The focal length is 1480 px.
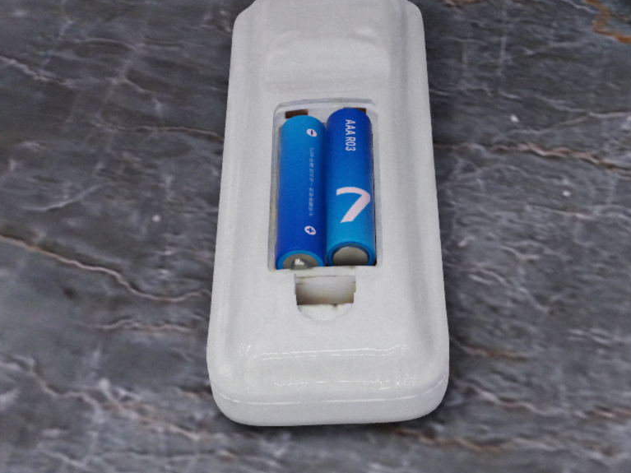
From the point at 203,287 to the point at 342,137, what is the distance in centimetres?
4.6

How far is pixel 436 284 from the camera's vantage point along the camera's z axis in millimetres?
310

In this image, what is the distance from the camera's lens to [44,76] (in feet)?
1.29

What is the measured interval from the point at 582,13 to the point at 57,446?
187mm

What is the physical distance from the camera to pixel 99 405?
0.31 m

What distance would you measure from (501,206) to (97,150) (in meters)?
0.10

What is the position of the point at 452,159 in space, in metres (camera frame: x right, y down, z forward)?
(0.033, -0.019, 0.361)

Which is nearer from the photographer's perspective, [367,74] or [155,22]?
[367,74]

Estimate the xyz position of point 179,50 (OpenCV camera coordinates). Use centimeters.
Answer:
(-3.6, -5.0, 39.8)

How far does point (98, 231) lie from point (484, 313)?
0.308 feet

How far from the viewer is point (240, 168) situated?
0.34m

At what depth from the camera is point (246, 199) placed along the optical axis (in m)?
0.33

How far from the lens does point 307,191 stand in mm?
316

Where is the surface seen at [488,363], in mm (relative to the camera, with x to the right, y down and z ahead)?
(37, 27, 314)

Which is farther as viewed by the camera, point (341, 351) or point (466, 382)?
point (466, 382)

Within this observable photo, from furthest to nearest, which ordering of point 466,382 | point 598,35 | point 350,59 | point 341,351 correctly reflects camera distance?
1. point 598,35
2. point 350,59
3. point 466,382
4. point 341,351

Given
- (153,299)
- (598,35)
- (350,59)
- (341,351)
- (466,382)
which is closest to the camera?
(341,351)

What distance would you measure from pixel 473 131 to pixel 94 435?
0.407ft

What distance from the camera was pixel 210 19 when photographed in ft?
1.33

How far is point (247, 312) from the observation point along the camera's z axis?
29.8 centimetres

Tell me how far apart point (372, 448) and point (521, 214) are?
0.07m

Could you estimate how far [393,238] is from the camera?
31.1 centimetres

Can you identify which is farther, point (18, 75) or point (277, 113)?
point (18, 75)
